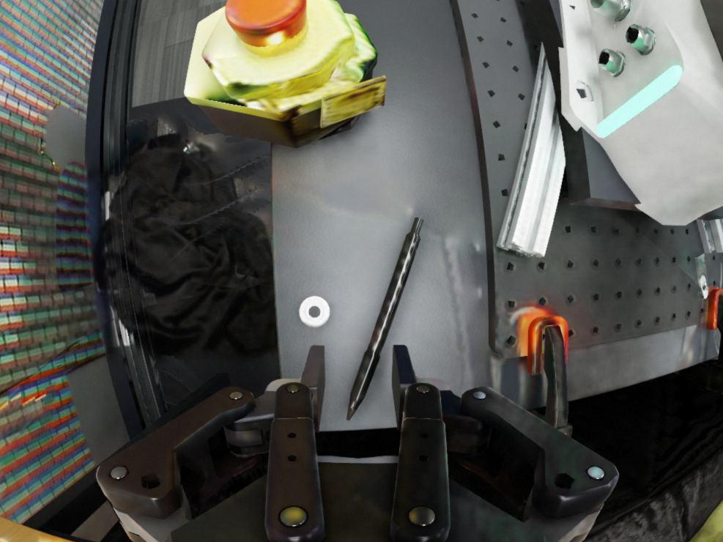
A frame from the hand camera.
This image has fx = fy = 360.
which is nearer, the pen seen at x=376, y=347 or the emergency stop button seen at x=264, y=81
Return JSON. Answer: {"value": "emergency stop button"}
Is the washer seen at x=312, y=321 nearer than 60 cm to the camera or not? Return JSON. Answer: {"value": true}
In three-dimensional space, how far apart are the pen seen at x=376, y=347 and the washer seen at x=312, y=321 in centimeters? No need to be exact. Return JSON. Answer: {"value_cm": 5}
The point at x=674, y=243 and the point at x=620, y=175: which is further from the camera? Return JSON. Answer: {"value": "point at x=674, y=243"}
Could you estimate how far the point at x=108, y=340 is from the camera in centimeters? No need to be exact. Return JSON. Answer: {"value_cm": 89}
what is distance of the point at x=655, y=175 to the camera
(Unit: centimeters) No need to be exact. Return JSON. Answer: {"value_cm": 16}
